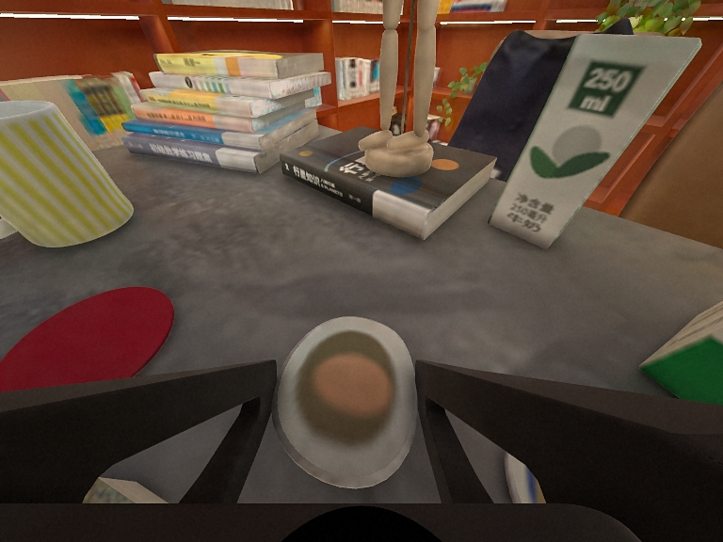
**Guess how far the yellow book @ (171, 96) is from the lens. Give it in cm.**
33.8

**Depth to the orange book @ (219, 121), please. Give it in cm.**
32.3

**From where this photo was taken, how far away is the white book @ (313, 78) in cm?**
37.7

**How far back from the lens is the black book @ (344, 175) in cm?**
25.4

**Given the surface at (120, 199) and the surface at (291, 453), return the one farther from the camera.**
surface at (120, 199)

